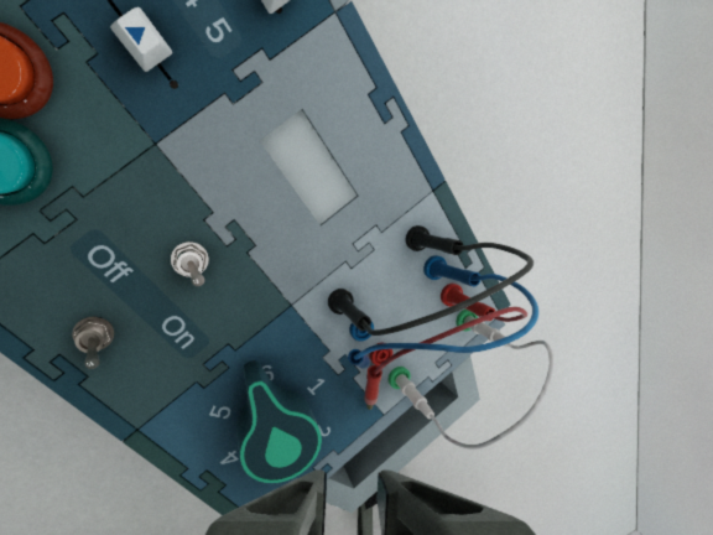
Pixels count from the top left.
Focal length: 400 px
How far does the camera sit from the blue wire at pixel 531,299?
16.7 cm.
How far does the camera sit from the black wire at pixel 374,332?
17.2 cm.
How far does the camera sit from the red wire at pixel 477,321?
16.4 cm.
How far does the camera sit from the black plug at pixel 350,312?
20.0 cm.
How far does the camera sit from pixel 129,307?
18.2 cm.
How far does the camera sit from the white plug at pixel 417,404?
22.7 cm.
